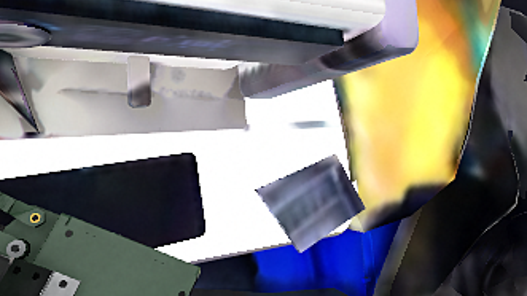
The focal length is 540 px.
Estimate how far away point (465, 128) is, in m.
0.70
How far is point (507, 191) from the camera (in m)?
0.86
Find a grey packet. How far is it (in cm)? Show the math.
Pixel: (327, 206)
Edge pixels: (295, 172), (334, 230)
Apparent span = sqrt((334 - 295)^2 + (230 - 172)^2) = 70 px
Actual span: about 7.7 cm
Distance from the camera = focal length * actual span / apparent span = 540 * 7.7 / 70 = 59.4 cm
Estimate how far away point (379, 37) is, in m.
0.37
